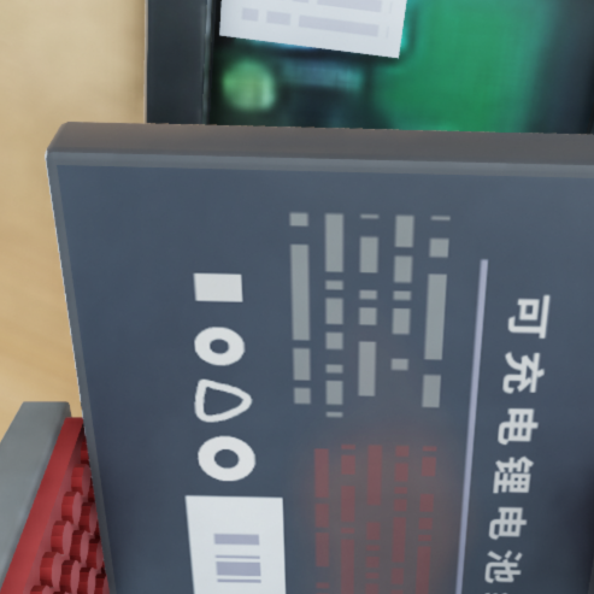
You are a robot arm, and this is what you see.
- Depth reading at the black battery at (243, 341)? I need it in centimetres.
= 10.6
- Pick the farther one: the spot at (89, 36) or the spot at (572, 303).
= spot at (89, 36)
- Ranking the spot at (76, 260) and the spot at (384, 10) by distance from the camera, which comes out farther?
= spot at (384, 10)
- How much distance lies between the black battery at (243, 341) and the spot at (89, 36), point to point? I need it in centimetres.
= 8.2
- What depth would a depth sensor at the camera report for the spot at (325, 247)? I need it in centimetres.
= 10.0
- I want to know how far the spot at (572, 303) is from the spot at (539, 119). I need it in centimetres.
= 6.4
